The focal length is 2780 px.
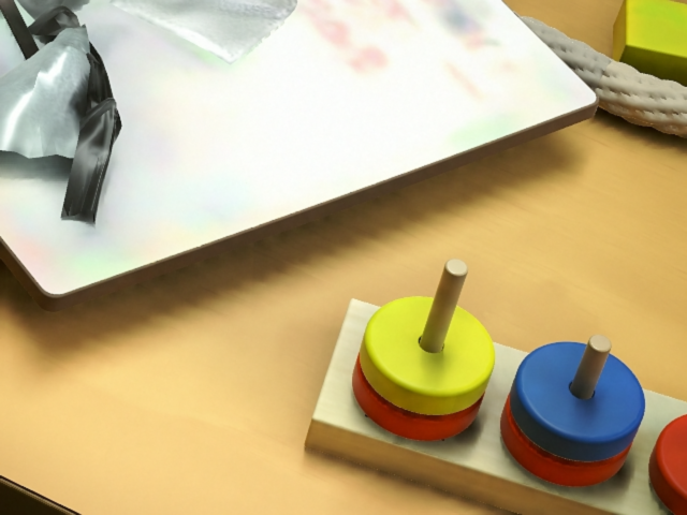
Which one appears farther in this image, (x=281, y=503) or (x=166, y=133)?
(x=166, y=133)

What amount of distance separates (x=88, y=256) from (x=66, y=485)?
2.54 inches

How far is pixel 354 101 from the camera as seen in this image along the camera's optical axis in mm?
805

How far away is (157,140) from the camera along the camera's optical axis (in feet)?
2.546

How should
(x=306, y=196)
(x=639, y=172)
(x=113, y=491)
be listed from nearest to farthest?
(x=113, y=491)
(x=306, y=196)
(x=639, y=172)

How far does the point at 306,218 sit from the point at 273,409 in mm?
59

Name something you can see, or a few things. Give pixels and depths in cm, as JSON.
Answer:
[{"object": "yellow ring", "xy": [472, 368], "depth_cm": 72.3}, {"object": "blue ring", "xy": [584, 427], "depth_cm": 71.6}]

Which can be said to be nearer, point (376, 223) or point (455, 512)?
point (455, 512)

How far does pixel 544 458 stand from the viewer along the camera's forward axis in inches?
28.40

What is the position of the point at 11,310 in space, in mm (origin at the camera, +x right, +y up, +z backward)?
(-90, -14, -749)

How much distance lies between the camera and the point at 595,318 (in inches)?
31.22

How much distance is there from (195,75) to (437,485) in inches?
5.76

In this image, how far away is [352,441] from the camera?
0.730 m

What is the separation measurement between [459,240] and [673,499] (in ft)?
0.383

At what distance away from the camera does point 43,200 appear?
0.750m

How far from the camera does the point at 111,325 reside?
29.64 inches

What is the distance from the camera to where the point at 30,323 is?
2.452 ft

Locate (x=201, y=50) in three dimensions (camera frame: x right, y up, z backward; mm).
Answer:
(-41, 60, -806)
